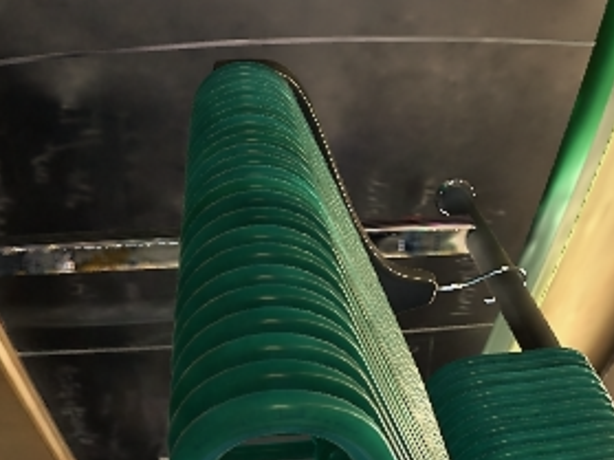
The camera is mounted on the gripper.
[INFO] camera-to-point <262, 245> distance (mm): 176
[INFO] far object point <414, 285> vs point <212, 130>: point <414, 285>
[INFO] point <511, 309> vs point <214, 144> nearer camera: point <214, 144>
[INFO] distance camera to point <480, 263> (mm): 554
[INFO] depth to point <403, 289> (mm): 512
